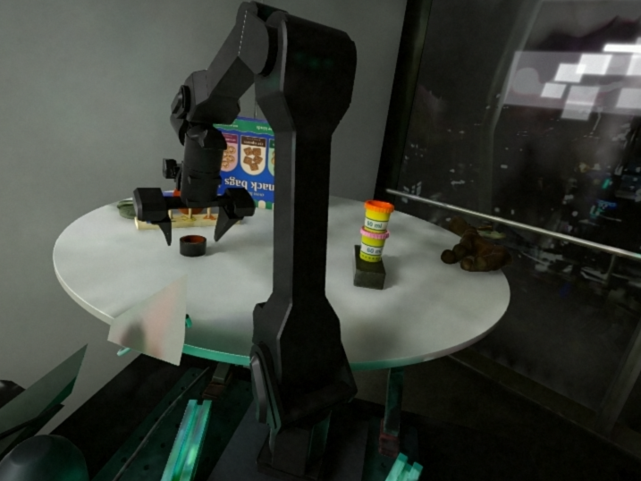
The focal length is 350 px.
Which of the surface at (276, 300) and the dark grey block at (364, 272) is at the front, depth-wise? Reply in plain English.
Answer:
Between the dark grey block at (364, 272) and the surface at (276, 300), the nearer to the camera turns out to be the surface at (276, 300).
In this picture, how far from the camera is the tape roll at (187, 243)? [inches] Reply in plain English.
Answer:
The tape roll at (187, 243) is at a depth of 23.7 inches.
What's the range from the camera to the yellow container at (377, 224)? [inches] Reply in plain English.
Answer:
The distance between the lens and the yellow container at (377, 224) is 23.3 inches.
